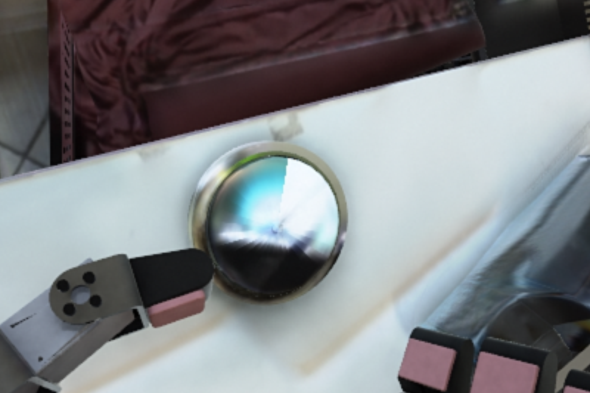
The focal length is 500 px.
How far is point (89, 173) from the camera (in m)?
0.248
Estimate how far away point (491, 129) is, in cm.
32.3
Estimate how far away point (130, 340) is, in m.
0.272
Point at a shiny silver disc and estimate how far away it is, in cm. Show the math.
Pixel: (283, 250)
Edge pixels: (227, 153), (312, 289)
Apparent size = sqrt((312 - 227)^2 + (289 - 153)^2) = 160 px
Actual size: about 9.1 cm
Distance = focal length * actual size / apparent size = 500 * 9.1 / 160 = 28.4 cm
